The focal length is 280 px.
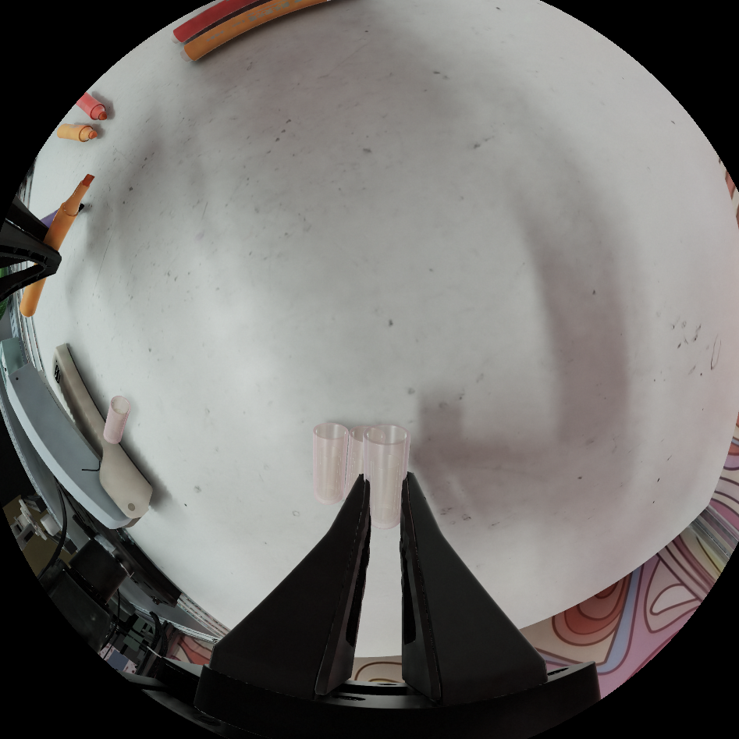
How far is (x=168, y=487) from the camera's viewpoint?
0.148 metres

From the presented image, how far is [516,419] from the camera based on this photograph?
0.380ft

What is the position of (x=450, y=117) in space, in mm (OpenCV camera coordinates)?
(35, -112, 82)

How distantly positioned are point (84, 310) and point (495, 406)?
268mm

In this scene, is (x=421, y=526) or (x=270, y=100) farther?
(x=270, y=100)

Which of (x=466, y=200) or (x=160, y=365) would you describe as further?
(x=160, y=365)

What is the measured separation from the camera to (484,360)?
110 millimetres

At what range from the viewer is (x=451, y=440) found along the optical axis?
4.76 inches

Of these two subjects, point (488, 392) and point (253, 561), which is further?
point (253, 561)

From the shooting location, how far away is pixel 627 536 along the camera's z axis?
13.9cm

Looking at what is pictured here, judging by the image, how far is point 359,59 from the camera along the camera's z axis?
0.074m

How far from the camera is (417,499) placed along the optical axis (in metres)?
0.075

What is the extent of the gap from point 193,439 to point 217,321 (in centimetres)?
7.2

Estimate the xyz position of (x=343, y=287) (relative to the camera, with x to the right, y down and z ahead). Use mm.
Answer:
(-10, -33, 107)

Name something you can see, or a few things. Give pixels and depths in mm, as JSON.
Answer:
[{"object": "stapler", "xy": [96, 486], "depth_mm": 108}, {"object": "translucent pen cap", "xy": [120, 416], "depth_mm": 122}]

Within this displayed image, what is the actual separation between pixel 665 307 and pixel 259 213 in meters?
0.224

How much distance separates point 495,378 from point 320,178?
4.51 inches

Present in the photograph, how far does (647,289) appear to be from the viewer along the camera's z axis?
9.2 cm
